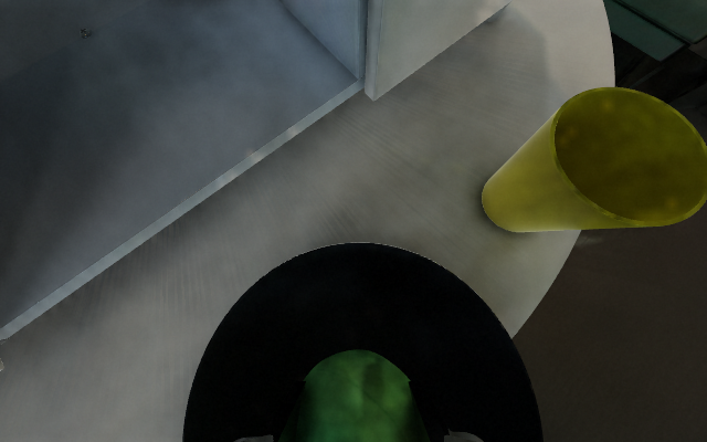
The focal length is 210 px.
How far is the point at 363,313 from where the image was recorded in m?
0.17

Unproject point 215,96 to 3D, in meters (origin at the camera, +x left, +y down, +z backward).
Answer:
(0.085, -0.077, -0.131)

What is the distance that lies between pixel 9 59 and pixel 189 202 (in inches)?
6.57

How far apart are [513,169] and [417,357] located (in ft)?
0.49

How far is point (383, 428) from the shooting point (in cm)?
7.9

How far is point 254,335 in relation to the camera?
14.0 centimetres

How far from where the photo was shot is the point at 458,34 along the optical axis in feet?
0.47

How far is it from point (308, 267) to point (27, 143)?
0.596ft

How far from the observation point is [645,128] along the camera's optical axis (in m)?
0.12

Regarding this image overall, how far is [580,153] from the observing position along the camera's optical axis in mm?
151

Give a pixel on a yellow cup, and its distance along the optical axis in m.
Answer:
[625,162], 0.134 m

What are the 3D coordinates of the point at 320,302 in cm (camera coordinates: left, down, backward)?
(2.6, 6.4, -16.7)

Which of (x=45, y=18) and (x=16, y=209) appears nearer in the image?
(x=16, y=209)

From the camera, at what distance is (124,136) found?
126mm

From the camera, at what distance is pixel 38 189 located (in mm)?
119

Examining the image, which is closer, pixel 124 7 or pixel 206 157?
pixel 206 157

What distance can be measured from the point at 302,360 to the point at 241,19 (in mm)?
247
